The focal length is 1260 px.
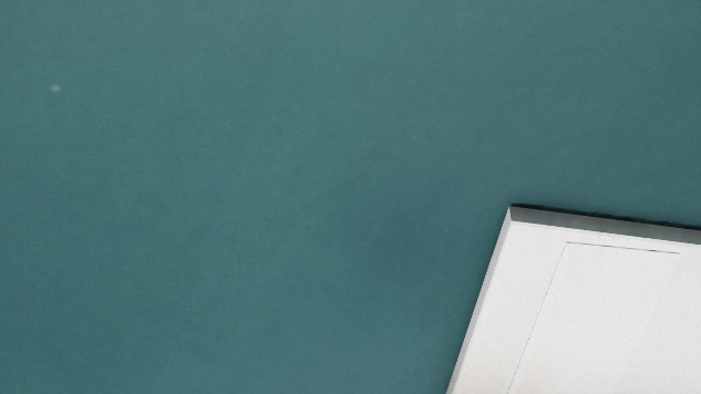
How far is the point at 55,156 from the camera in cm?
27.5

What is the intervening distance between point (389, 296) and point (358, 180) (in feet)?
0.130

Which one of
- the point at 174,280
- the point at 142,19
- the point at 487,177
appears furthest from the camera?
the point at 174,280

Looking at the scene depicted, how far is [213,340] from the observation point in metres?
0.320

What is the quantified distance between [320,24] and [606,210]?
84 mm

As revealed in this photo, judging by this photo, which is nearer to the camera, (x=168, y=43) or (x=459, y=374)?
(x=168, y=43)

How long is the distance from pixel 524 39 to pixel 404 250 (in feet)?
0.216

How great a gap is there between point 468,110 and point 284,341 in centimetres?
8.8

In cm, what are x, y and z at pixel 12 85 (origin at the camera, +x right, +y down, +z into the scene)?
(-7.1, -2.3, 26.1)

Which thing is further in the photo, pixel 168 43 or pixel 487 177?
pixel 487 177

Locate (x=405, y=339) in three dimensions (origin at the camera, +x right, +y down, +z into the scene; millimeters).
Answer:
(14, 36, 320)

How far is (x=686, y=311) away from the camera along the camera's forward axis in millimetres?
305

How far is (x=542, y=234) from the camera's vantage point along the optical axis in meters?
0.286

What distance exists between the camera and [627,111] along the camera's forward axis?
0.268 metres

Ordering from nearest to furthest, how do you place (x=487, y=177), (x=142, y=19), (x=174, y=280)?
(x=142, y=19), (x=487, y=177), (x=174, y=280)

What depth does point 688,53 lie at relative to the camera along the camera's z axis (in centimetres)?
25.7

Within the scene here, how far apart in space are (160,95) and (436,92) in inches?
2.29

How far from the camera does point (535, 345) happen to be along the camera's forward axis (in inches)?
12.31

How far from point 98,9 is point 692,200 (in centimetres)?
13.9

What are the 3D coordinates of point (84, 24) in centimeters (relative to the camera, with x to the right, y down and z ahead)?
(-5.3, -3.5, 25.1)

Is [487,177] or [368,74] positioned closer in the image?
[368,74]

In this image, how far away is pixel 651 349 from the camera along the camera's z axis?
315mm

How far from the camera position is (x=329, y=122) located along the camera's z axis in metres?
0.269
